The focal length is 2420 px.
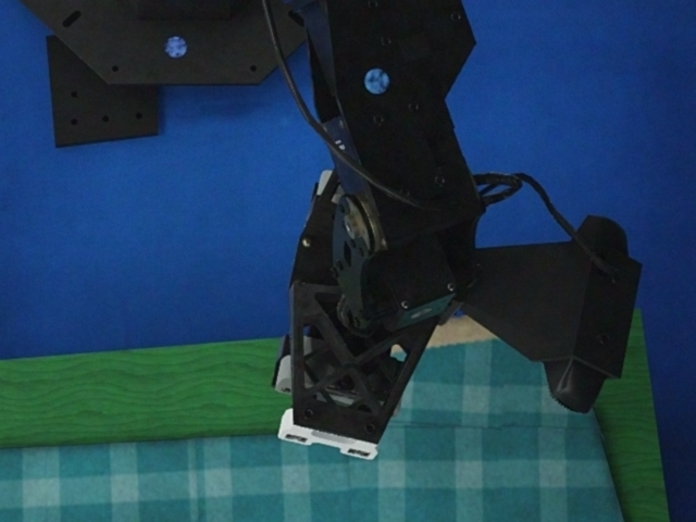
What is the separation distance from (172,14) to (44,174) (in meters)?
0.118

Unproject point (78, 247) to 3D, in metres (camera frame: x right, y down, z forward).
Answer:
(-0.153, -0.008, 1.378)

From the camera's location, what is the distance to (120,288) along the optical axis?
1371 millimetres

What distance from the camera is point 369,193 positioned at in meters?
0.994

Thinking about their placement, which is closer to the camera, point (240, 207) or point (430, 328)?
point (430, 328)

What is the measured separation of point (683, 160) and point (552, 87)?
8.7cm

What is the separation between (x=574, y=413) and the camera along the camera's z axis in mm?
1261

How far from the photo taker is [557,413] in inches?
49.64

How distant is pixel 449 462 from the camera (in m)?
1.251

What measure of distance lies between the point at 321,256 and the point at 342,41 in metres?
0.158

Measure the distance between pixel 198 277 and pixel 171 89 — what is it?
11.6 cm

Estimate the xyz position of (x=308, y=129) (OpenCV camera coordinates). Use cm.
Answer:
(-2.3, -7.6, 140.5)

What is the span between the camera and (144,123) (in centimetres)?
139.7

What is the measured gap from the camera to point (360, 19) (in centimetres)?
99.3

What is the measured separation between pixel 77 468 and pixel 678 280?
1.207ft

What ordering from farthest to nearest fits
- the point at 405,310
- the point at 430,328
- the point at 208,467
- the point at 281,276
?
the point at 281,276, the point at 208,467, the point at 430,328, the point at 405,310

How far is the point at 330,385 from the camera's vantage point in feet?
3.657

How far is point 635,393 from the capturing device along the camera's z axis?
127.1 centimetres

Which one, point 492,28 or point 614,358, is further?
point 492,28

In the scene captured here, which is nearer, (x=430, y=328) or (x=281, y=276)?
(x=430, y=328)

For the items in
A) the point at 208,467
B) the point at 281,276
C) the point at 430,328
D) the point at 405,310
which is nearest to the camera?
the point at 405,310

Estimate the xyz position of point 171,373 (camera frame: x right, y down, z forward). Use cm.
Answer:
(-9.2, 5.9, 126.7)

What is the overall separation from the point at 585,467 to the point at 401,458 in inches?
3.75
